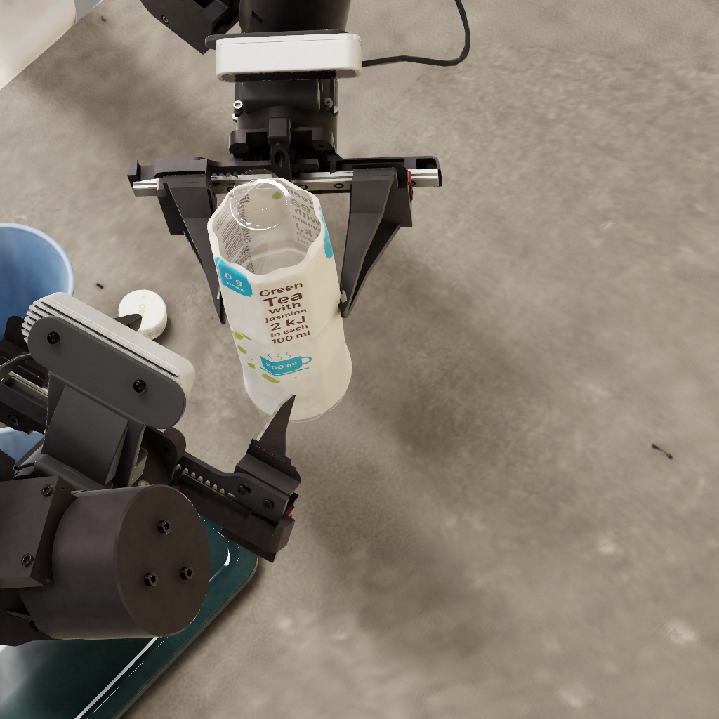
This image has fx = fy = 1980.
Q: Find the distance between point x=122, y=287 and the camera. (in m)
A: Roughly 1.26 meters.
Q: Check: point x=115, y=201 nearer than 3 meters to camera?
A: Yep.
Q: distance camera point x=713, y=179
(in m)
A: Roughly 1.33 meters.
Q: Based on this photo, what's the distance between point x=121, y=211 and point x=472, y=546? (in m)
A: Roughly 0.32 meters.
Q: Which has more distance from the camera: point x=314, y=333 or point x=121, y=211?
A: Point x=121, y=211.
